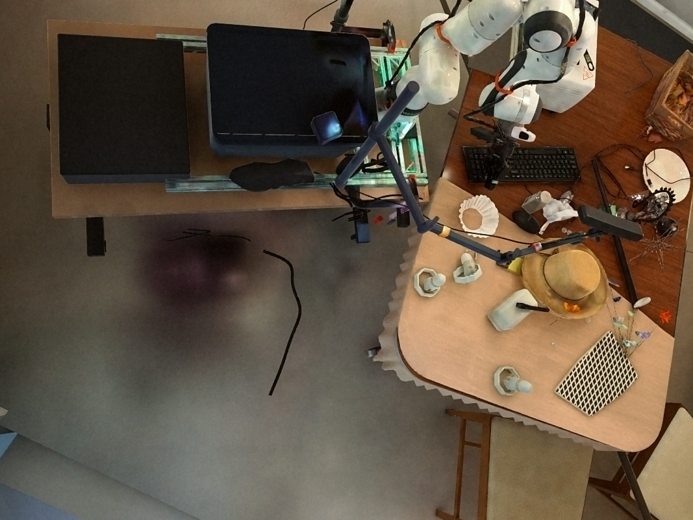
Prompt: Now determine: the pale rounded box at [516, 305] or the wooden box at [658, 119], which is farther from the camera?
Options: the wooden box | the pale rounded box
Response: the wooden box

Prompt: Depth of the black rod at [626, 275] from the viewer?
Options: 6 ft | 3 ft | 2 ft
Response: 6 ft

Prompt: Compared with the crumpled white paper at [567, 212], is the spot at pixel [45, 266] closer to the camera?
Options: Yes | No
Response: No

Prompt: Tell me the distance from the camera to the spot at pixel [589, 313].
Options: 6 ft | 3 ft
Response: 6 ft

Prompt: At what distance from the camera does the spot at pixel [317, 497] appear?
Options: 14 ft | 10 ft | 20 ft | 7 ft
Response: 7 ft

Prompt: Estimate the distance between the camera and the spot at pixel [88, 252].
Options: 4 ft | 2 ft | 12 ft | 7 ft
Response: 7 ft

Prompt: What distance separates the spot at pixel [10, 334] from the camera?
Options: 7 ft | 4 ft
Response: 7 ft

